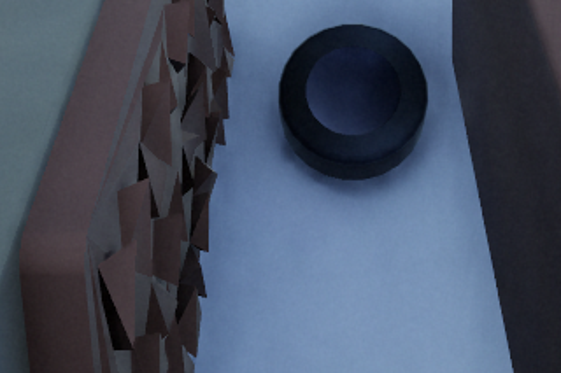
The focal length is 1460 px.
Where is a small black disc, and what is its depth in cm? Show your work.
Position in the image: (337, 90)
Endpoints: (353, 22), (353, 179)
Apparent size = 179 - 22 = 157 px
Real size ≈ 1.1 cm
Distance from the camera = focal length * real size / apparent size = 1460 * 1.1 / 157 = 10.2 cm
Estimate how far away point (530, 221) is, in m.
0.060
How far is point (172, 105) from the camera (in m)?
0.060
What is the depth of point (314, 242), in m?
0.106
